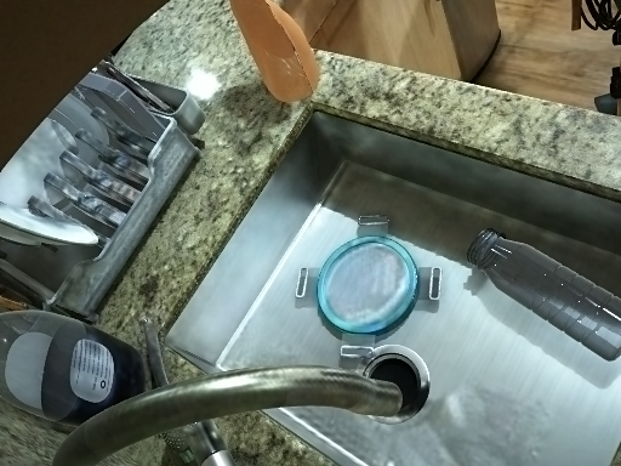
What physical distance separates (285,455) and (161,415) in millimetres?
365

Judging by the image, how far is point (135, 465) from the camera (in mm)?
670

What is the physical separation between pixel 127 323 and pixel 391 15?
36.22 inches

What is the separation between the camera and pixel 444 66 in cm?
160.5

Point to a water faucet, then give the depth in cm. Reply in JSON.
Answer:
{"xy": [175, 410], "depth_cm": 29.4}

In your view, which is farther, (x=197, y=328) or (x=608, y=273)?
(x=197, y=328)

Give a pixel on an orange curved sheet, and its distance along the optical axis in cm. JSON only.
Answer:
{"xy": [295, 66], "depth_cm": 79.8}

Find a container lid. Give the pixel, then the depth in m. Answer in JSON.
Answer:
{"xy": [369, 290], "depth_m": 0.831}

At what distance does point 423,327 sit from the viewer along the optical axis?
2.606ft

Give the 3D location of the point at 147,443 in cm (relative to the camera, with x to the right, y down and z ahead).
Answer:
(-19.4, 25.1, 69.7)

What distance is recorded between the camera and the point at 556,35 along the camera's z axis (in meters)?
1.759

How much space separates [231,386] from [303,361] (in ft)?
1.813

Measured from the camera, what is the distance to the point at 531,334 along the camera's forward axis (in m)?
0.735

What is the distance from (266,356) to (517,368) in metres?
0.352

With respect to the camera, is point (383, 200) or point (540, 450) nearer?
point (540, 450)

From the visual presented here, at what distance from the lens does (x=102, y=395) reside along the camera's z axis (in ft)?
2.137

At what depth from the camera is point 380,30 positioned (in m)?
1.312

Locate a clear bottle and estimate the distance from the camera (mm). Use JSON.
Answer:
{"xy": [569, 294], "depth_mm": 673}

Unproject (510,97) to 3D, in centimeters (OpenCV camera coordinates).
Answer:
(24.4, -16.5, 71.5)

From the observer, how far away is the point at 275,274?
0.922m

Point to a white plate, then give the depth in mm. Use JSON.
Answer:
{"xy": [53, 227], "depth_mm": 802}

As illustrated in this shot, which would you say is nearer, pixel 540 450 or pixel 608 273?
pixel 540 450
